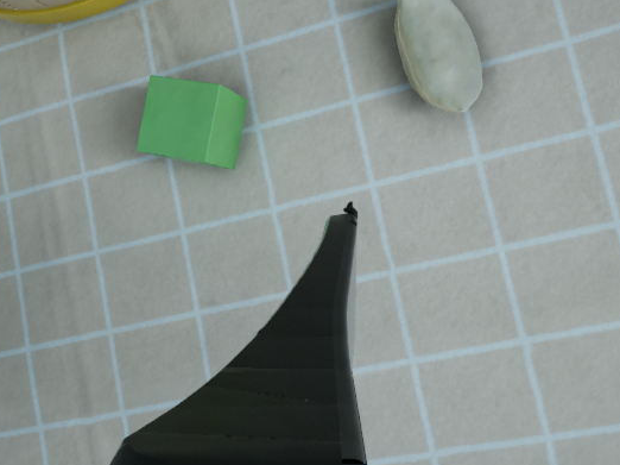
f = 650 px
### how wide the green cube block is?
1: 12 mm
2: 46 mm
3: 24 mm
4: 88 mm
2

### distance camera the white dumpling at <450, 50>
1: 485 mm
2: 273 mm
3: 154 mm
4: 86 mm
2

